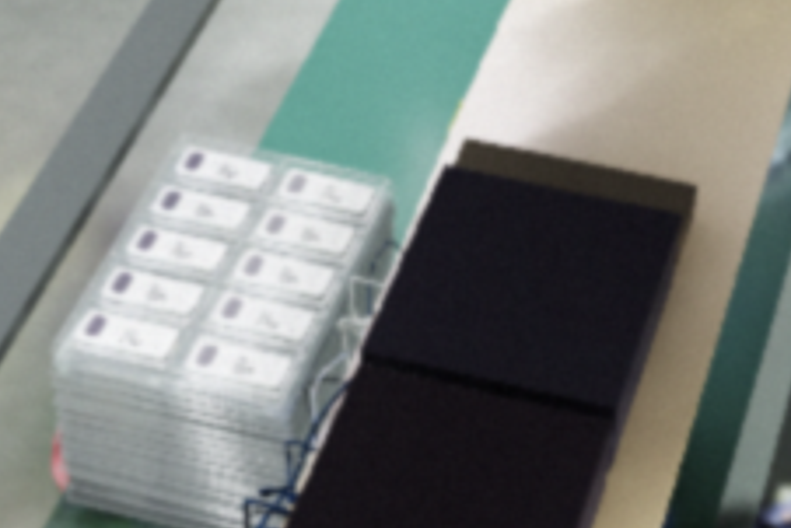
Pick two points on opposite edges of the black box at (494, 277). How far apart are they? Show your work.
Physical size ≈ 35.2 cm
Endpoints: (409, 241), (650, 343)
Apparent size = √((650 - 409)² + (343 - 241)²) = 262 px
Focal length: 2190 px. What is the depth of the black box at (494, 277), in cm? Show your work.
Depth = focal length × physical size / apparent size = 2190 × 35.2 / 262 = 294.2 cm
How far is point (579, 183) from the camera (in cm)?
306.3
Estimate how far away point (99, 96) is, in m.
2.832
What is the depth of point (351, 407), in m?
2.689
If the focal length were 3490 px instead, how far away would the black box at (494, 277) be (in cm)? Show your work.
Depth = focal length × physical size / apparent size = 3490 × 35.2 / 262 = 468.9 cm
